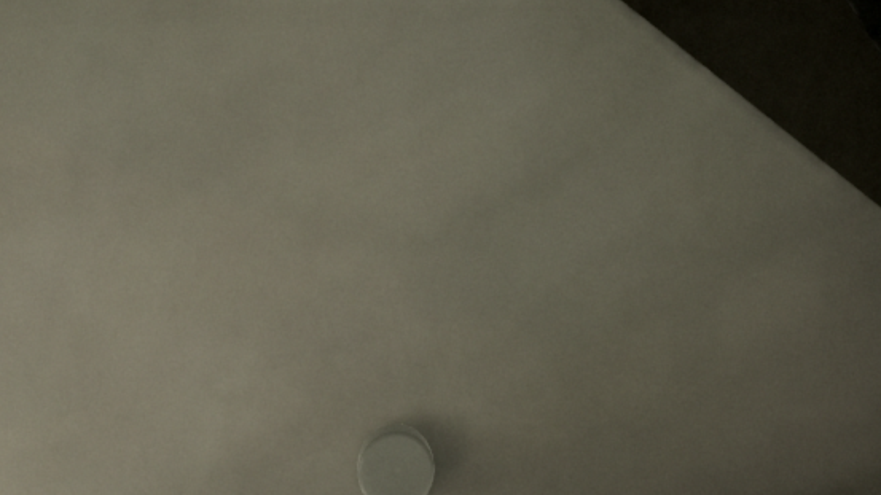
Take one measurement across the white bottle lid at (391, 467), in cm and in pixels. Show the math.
Real size ≈ 2.6 cm
Opposite edges: (356, 467), (434, 467)
Apparent size = 434 - 356 = 78 px
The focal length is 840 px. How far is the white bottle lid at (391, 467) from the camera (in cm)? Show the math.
Distance = focal length × real size / apparent size = 840 × 2.6 / 78 = 28.0 cm
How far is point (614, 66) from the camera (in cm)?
26.5
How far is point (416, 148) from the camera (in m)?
0.27
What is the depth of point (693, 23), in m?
0.97
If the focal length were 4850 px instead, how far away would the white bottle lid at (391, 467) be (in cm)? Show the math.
Distance = focal length × real size / apparent size = 4850 × 2.6 / 78 = 161.7 cm
